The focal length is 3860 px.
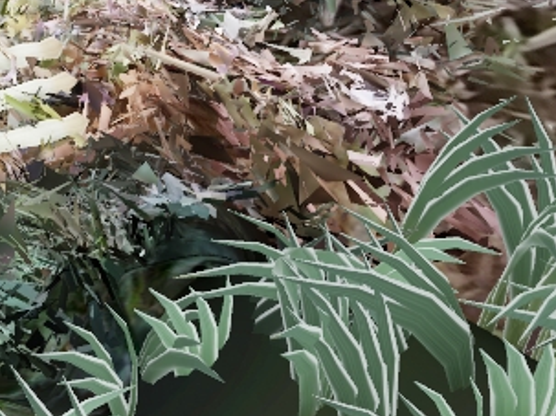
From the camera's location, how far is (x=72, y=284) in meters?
4.159

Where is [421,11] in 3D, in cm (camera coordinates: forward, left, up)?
(504.6, -18.7, 25.7)

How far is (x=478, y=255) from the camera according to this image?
4.826m

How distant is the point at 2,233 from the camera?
4167mm

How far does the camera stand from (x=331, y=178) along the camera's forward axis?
14.645 feet

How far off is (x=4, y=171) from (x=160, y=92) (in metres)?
0.204

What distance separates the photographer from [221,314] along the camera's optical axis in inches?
164.00

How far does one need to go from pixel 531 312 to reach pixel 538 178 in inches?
6.19

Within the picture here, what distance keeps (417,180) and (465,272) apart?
0.132m

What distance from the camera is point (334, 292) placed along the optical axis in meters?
4.067

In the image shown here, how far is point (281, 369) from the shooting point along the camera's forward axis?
13.568 ft

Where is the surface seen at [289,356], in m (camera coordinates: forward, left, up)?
(4.000, -0.011, -0.154)

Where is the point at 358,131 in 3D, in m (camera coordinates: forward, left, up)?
(4.748, -0.099, 0.095)

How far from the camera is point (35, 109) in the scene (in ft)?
13.977

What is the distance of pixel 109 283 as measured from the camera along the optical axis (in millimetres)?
4141
